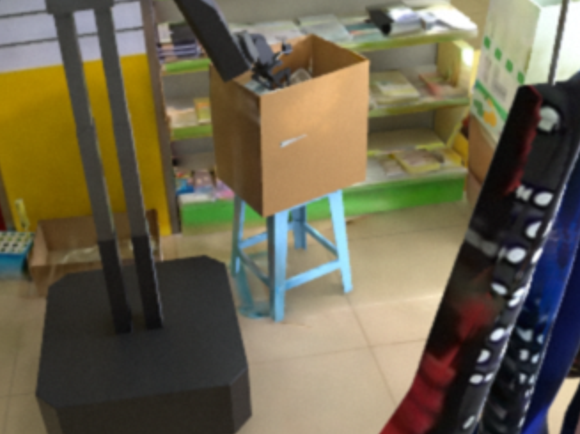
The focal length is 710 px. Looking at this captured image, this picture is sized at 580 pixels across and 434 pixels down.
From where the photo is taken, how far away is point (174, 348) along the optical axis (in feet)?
6.784

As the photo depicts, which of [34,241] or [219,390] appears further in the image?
[34,241]

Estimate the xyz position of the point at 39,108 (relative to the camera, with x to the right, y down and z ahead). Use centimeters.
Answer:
(-93.7, -40.7, 254.7)

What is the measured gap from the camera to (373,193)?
3044 millimetres

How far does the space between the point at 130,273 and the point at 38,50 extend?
34.43 inches

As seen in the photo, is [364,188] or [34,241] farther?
[364,188]

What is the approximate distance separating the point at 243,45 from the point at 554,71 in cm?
108.2

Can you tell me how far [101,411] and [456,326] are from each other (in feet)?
3.893

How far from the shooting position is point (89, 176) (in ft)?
5.917

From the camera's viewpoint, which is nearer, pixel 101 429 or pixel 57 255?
pixel 101 429

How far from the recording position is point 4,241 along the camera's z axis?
8.949 feet

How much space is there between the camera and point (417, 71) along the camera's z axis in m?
3.160

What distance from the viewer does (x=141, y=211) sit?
189.7cm

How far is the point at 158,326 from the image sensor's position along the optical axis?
2.131m

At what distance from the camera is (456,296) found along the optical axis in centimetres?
106.2

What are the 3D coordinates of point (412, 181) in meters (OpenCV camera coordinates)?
(0.498, -0.148, 3.046)

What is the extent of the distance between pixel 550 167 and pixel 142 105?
1.948m
